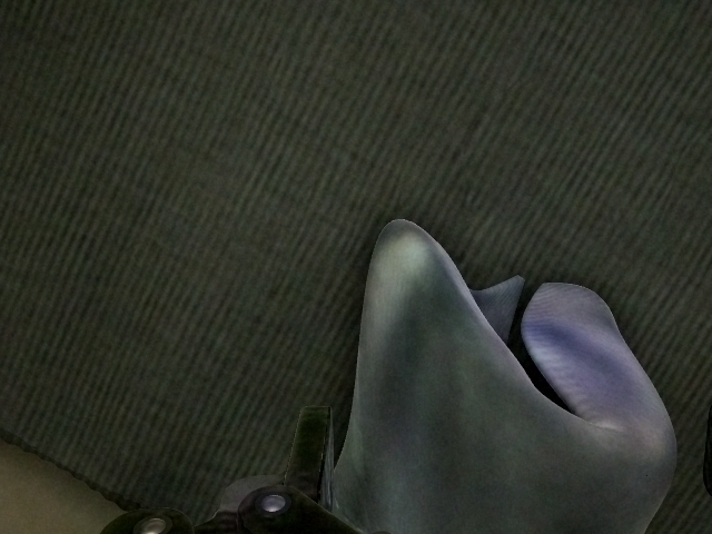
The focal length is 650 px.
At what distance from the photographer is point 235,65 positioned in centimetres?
18.5

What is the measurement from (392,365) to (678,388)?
94mm

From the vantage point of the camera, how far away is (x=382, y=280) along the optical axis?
17.5 cm

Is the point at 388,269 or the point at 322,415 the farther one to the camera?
the point at 388,269

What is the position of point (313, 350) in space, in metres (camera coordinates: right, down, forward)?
(-0.013, 0.026, 0.201)

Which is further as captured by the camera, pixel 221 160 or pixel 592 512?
pixel 221 160

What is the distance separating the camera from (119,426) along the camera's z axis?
0.655 feet

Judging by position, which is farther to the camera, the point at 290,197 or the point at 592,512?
the point at 290,197

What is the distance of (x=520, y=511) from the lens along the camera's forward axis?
0.15 metres

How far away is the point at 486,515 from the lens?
0.15 meters

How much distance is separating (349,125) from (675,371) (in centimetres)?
12.4

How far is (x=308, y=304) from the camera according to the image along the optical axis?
7.79 inches

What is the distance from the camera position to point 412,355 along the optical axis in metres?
0.17

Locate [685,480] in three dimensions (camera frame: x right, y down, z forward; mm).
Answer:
(104, 67, 207)

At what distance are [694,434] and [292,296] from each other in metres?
0.13

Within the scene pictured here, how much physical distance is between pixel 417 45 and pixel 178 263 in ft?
0.31

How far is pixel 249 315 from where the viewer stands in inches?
7.74

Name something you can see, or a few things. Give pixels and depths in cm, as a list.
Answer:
- blue cloth napkin [433, 414]: 16.6 cm
